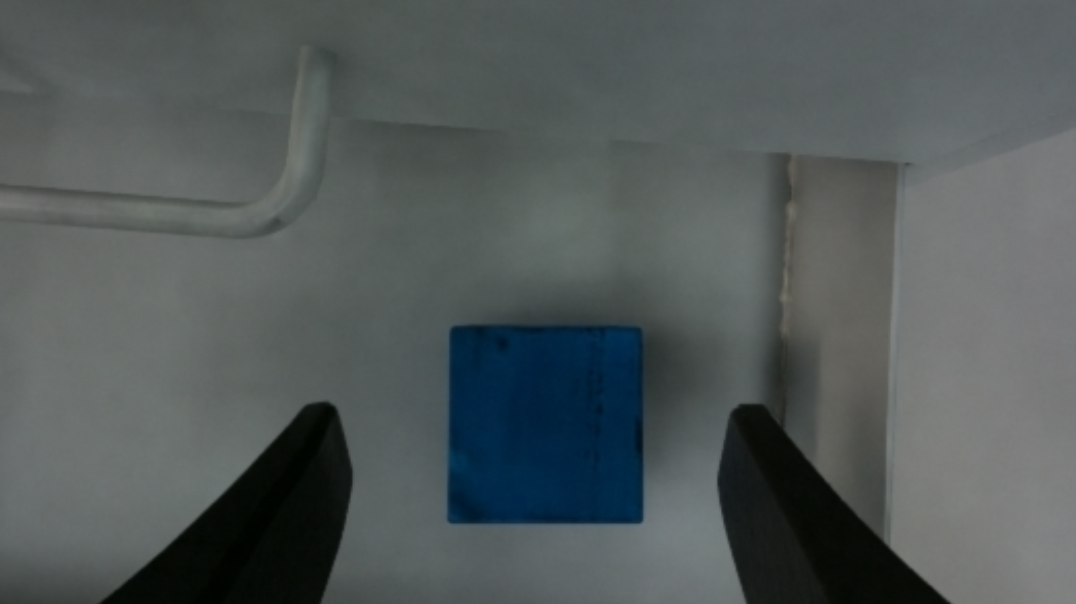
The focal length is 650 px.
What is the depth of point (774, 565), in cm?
9.7
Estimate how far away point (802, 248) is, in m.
0.203
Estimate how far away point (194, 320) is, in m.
0.208
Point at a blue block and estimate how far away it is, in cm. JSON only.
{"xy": [541, 417], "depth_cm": 16.0}
